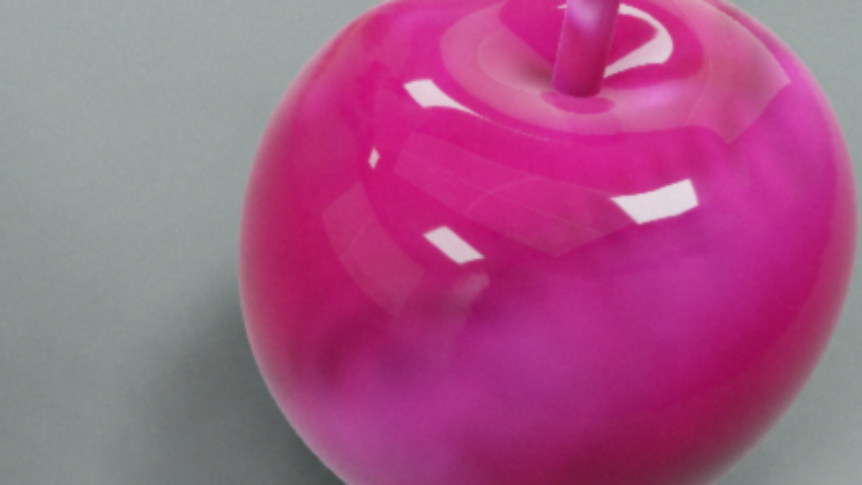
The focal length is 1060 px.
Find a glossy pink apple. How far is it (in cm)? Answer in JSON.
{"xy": [547, 206], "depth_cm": 10.8}
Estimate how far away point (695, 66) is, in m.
0.125
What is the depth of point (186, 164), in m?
0.201
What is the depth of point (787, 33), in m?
0.262
